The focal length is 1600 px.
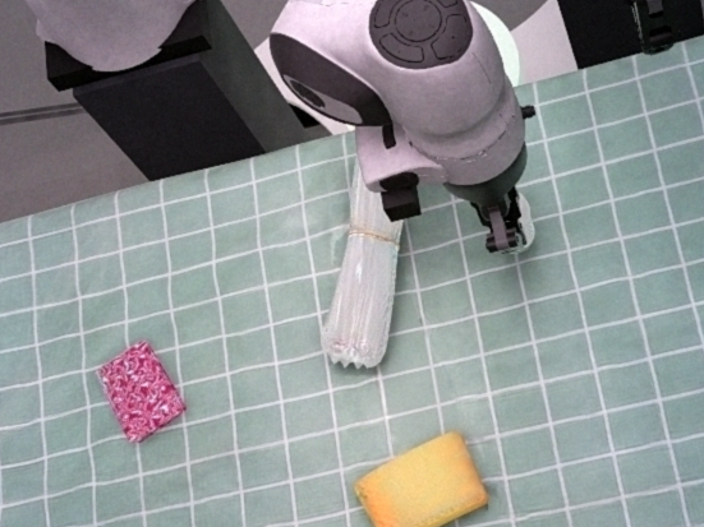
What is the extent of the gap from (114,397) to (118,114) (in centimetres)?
34.8

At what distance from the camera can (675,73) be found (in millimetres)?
1461

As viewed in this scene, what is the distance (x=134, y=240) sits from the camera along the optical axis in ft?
5.102

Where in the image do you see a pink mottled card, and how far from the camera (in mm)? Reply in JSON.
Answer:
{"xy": [150, 407], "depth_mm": 1477}

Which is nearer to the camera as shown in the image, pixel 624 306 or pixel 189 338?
pixel 624 306

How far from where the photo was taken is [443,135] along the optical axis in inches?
45.58

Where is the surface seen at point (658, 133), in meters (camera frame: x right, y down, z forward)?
(0.277, -0.118, 1.444)

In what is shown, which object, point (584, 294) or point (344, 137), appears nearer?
point (584, 294)

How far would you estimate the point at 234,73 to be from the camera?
1752 millimetres

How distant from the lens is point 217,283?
150.9cm

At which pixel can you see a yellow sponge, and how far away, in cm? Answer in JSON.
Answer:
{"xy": [419, 497], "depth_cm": 134.6}

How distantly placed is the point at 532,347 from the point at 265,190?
0.313 metres

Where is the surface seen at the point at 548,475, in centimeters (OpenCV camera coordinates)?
(16.6, 17.9, 135.4)

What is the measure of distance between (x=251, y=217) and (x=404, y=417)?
0.260 m

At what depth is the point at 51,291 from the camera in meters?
1.559

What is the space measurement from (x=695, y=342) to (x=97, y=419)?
1.808ft

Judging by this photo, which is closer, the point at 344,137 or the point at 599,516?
the point at 599,516

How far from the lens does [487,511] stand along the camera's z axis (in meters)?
1.355

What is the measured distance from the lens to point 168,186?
1.569 meters
